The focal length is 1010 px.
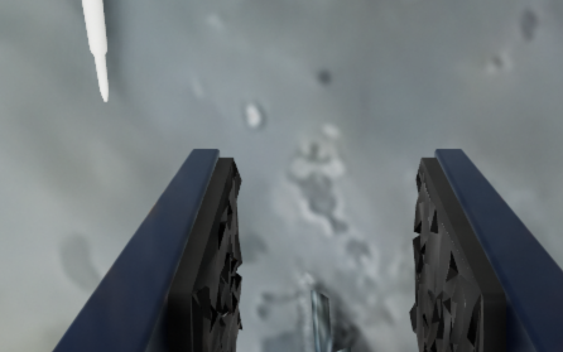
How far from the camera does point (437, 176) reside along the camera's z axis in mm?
123

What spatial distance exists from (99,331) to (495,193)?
5.3cm

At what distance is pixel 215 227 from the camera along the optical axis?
4.15 inches

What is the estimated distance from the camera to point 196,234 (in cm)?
10.2

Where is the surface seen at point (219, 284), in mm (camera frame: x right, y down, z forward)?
(-7, 11, 107)

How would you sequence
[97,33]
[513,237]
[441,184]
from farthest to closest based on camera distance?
[97,33] → [441,184] → [513,237]

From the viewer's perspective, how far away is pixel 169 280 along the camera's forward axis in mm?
87

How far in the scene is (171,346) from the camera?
0.086m

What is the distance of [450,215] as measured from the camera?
0.107 meters

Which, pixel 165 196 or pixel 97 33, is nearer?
pixel 165 196

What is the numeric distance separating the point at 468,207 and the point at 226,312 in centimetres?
2.9

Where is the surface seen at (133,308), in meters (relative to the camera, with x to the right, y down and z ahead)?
(-0.012, 0.011, 0.081)

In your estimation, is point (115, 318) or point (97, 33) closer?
point (115, 318)

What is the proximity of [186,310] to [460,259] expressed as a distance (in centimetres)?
2.8

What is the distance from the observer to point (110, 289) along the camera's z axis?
8.5 centimetres

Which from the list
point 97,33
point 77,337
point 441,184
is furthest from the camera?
point 97,33

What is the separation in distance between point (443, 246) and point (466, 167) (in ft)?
0.065

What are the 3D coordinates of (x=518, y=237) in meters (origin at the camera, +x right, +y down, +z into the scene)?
(0.023, 0.006, 0.097)

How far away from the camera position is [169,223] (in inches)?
4.03

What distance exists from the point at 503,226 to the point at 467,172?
2.2 centimetres

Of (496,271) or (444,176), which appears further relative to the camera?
(444,176)

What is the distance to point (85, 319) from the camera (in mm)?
79
